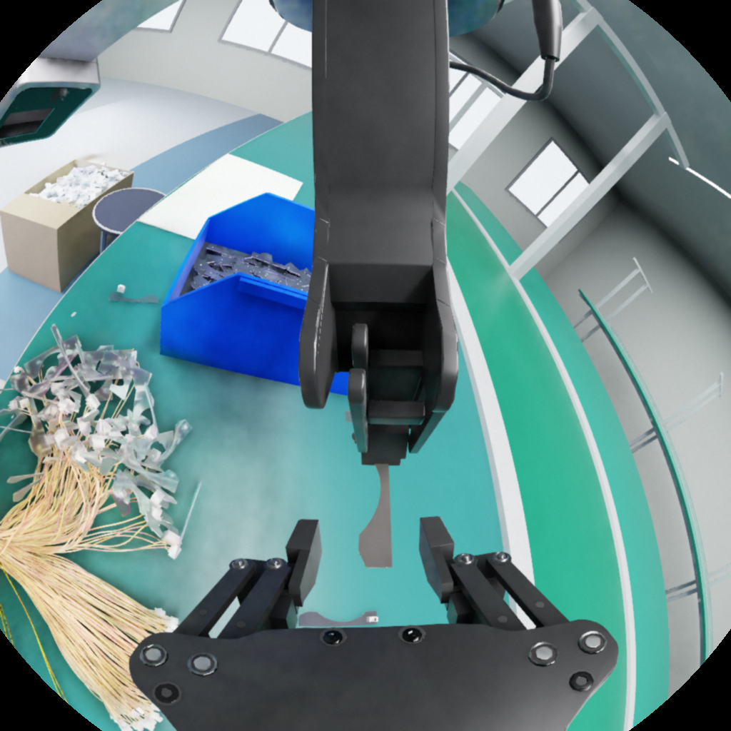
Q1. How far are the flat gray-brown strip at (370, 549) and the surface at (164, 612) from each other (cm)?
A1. ~13.6 cm.

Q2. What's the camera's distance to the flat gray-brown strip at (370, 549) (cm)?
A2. ~8.6 cm.

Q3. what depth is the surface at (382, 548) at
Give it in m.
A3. ~0.086 m.

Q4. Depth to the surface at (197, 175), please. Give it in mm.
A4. ~357 mm.

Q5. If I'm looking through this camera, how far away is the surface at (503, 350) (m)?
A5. ~0.526 m.

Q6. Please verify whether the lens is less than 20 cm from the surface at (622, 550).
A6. No.

